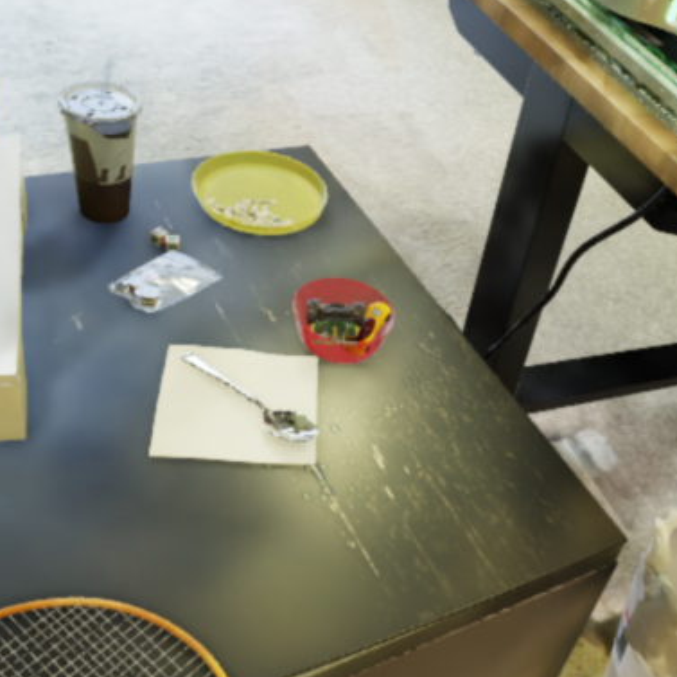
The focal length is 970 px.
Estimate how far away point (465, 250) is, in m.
2.06
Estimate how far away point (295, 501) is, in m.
0.97
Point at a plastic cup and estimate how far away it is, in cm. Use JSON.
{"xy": [101, 194], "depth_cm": 119.1}
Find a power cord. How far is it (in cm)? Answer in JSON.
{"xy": [649, 205], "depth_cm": 103.2}
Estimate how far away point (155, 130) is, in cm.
212.5
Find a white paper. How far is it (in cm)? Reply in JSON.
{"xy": [187, 422], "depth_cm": 101.1}
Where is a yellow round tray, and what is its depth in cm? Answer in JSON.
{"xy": [304, 191], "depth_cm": 137.0}
